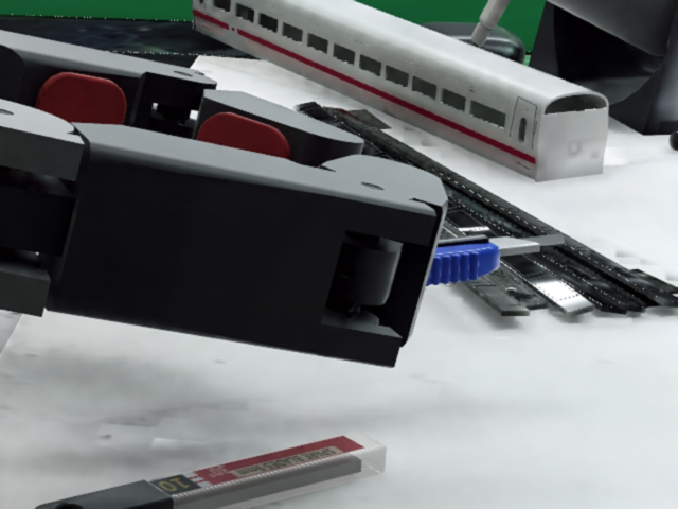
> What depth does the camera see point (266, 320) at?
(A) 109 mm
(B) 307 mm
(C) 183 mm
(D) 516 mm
D
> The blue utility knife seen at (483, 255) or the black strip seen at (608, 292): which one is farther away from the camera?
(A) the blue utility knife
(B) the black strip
B
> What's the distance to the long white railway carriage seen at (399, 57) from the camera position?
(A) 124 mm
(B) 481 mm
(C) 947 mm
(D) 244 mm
C
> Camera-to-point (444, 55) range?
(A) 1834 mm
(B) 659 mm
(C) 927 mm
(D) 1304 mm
C
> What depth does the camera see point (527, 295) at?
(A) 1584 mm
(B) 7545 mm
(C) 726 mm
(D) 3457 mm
C
